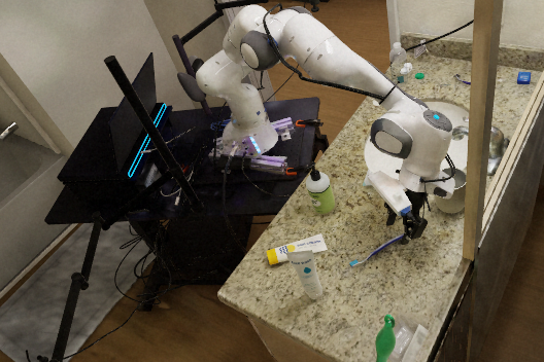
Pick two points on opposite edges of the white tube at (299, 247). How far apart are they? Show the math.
Physical size ≈ 16.0 cm
Edge pixels: (268, 257), (324, 241)
Size in pixels = √((324 - 268)² + (257 - 241)²) = 58 px
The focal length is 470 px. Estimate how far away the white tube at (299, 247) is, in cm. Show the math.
Distance from the camera = focal length · physical size / size in pixels = 470 · 16.0 / 58 = 129.7 cm
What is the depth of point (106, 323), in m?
2.263
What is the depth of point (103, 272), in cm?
247.3
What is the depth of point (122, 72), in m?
1.240
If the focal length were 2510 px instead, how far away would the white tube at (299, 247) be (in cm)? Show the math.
Distance from the camera = focal length · physical size / size in pixels = 2510 · 16.0 / 58 = 692.4 cm
